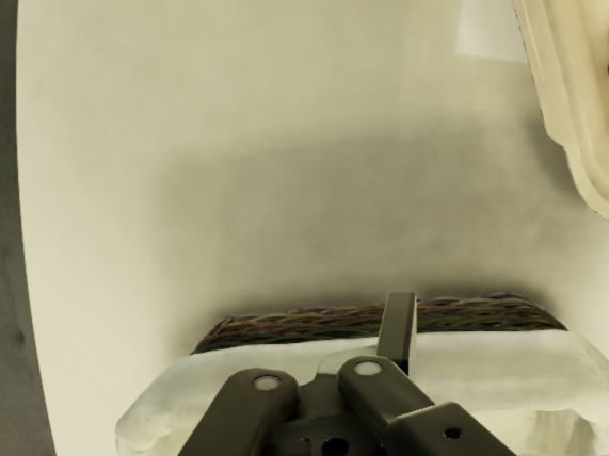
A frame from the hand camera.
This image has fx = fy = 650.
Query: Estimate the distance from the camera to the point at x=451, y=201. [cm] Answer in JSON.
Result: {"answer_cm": 26.4}
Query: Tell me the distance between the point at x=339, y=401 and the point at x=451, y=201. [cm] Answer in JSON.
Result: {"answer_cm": 16.0}
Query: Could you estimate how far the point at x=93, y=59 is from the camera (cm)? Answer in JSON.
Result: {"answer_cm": 27.3}
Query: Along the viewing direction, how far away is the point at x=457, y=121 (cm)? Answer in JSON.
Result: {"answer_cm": 25.3}
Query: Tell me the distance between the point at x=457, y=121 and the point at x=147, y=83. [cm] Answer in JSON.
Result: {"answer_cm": 13.2}
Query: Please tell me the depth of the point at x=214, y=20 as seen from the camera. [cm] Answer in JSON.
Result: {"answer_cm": 25.8}
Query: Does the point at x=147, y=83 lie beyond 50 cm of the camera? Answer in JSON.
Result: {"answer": false}
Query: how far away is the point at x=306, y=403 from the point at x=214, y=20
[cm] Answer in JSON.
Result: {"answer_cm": 18.6}
